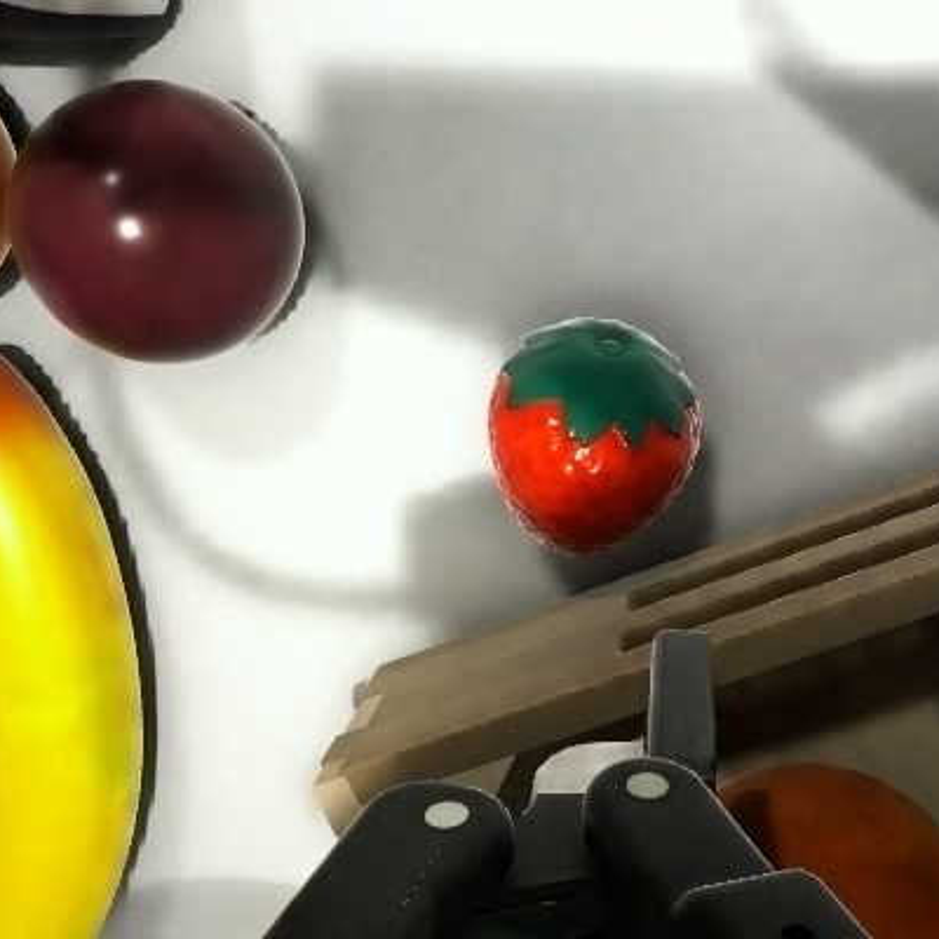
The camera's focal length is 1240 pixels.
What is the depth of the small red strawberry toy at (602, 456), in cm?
24.6
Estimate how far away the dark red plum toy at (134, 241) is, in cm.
23.1
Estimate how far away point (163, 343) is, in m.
0.234
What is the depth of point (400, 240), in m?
0.266
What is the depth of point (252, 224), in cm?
23.1
